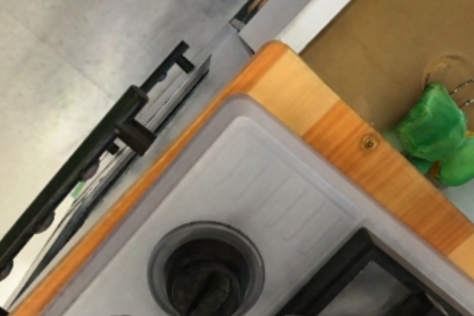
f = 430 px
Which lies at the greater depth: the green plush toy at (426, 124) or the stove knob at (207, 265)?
the green plush toy
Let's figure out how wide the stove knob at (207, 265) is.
1.3 in
